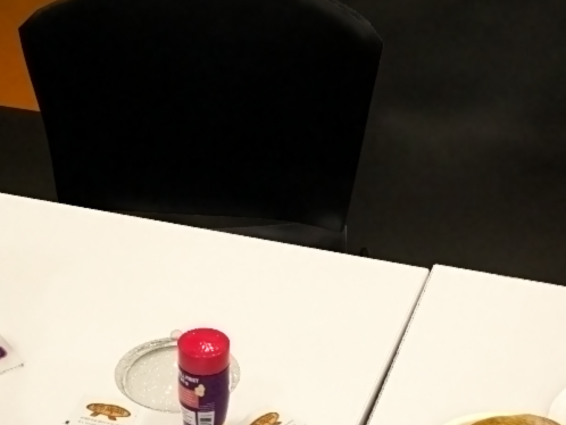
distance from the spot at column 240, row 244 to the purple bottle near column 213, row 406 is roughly 39 cm
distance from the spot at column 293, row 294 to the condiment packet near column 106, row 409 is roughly 28 cm
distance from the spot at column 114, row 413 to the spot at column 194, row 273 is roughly 27 cm
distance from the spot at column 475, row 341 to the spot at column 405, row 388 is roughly 11 cm
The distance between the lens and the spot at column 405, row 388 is 210 cm.
